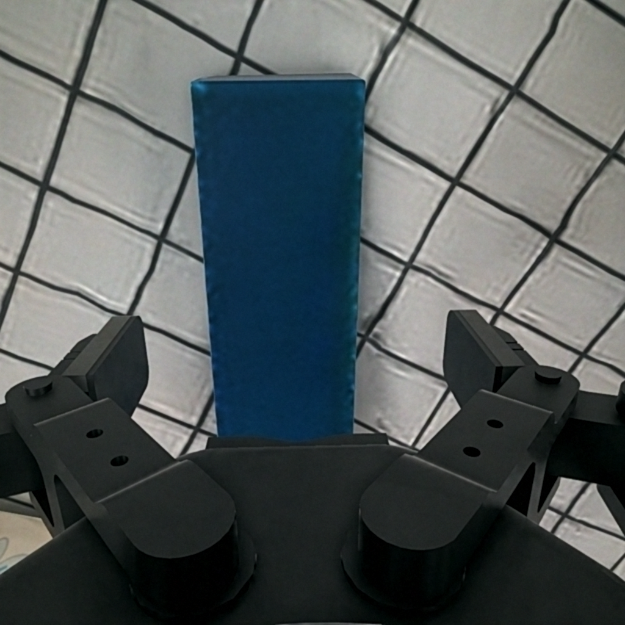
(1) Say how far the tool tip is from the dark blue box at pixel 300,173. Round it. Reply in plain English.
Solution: That's about 5cm.
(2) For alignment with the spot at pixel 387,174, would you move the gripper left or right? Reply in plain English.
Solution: For the spot at pixel 387,174, it's right.
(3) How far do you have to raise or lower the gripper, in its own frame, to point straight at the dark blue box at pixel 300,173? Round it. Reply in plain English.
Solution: You'd move 4cm up.
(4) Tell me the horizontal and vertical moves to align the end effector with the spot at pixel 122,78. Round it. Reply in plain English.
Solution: Adjust 6cm to the left and 7cm up.
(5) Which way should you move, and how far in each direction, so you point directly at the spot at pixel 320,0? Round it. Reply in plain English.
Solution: That's 1cm to the right and 10cm up.
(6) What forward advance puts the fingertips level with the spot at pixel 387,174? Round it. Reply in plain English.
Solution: Still 7cm.
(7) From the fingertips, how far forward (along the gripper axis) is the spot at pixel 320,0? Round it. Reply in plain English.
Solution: I'd say 6cm.
